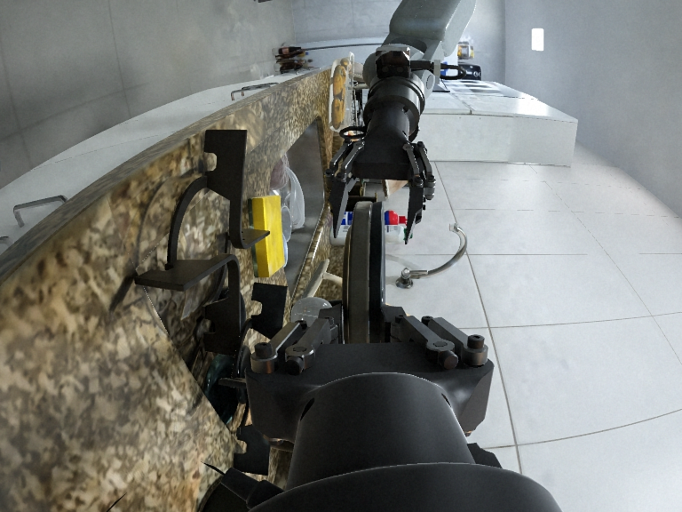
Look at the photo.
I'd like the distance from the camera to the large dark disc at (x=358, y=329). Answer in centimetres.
approximately 20.3 cm

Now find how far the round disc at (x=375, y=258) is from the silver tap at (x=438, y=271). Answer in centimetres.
approximately 79.7 cm

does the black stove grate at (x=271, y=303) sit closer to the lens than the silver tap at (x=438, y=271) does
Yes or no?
yes

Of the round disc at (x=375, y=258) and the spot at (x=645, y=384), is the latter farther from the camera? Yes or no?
yes

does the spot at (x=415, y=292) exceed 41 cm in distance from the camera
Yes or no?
yes

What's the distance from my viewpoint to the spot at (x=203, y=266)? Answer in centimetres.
approximately 25.2 cm

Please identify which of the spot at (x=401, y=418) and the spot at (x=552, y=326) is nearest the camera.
the spot at (x=401, y=418)

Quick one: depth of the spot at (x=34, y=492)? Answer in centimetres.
approximately 9.7 cm

